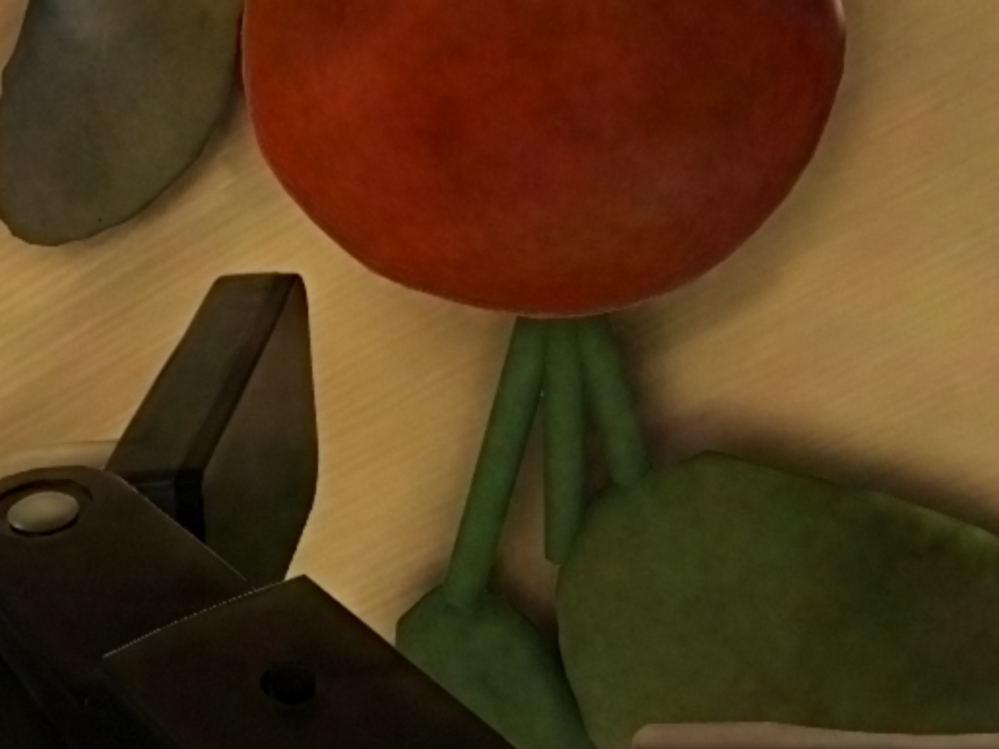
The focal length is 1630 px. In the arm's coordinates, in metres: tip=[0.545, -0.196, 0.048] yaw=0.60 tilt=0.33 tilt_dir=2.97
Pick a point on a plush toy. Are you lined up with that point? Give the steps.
Plush toy: at (462, 55)
Where the gripper would land: (875, 188)
Offset right in the picture ~ -0.042 m
Offset up in the picture ~ 0.023 m
Picture right, in the arm's axes = (cos(yaw), sin(yaw)) = (cos(0.60), sin(0.60)) = (0.825, 0.565)
Picture up, in the arm's axes = (-sin(yaw), cos(yaw)) = (-0.565, 0.825)
Move = offset right * picture right + offset up * picture up = -0.042 * (0.825, 0.565) + 0.023 * (-0.565, 0.825) = (-0.048, -0.005) m
New position = tip + move = (0.545, -0.196) + (-0.048, -0.005) = (0.497, -0.201) m
Distance to move = sqrt((-0.048)**2 + (-0.005)**2) = 0.048 m
Lined up (within 0.02 m)? 0.048 >= 0.02, so no
